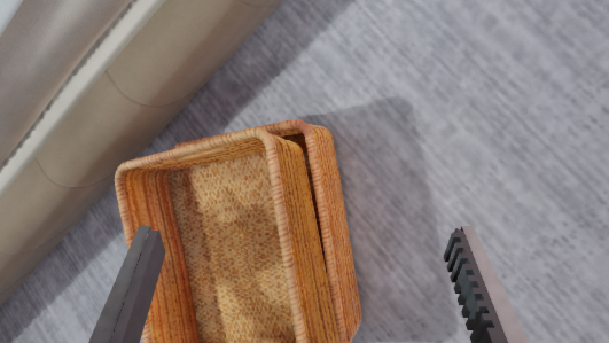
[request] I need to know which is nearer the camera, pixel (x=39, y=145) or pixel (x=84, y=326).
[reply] pixel (x=39, y=145)
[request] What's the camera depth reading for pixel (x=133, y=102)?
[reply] 26.2 in
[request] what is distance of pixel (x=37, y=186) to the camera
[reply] 29.4 in
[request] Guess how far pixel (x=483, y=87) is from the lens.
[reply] 26.8 in
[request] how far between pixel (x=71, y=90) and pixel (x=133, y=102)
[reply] 4.2 in
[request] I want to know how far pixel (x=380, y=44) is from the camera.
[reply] 28.9 in
